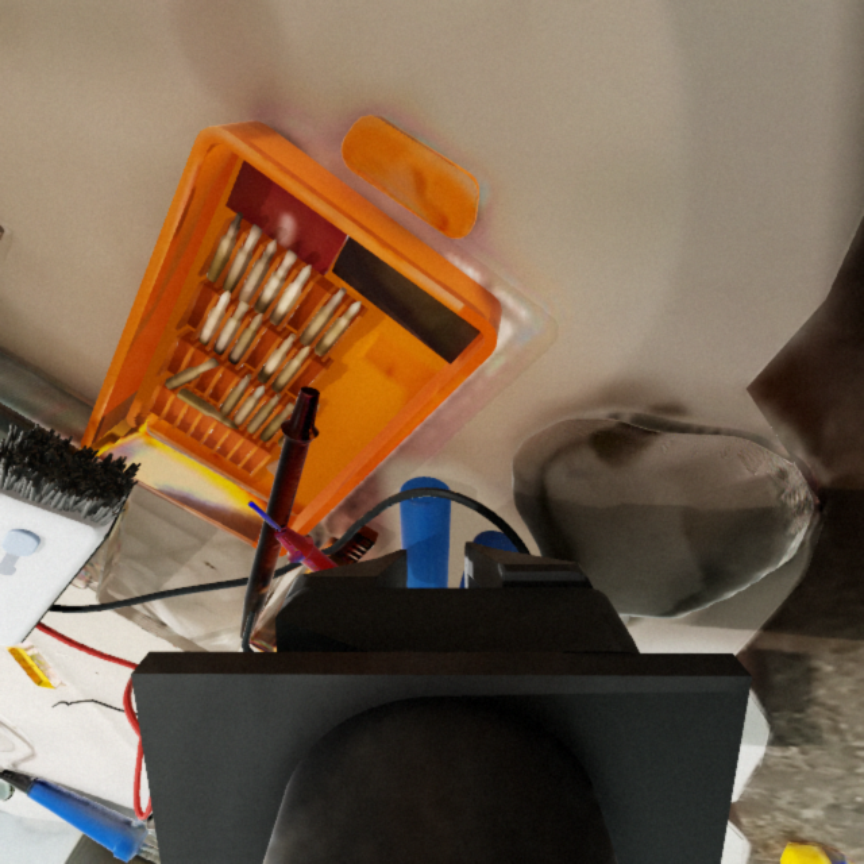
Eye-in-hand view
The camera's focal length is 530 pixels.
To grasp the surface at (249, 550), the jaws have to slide left.
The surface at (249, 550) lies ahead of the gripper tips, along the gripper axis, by thirty-five millimetres.
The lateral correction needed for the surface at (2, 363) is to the left.
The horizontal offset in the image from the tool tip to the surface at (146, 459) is one hundred seven millimetres left.
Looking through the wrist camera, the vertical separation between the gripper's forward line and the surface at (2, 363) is seventy-one millimetres up.
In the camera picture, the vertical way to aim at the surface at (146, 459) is up.
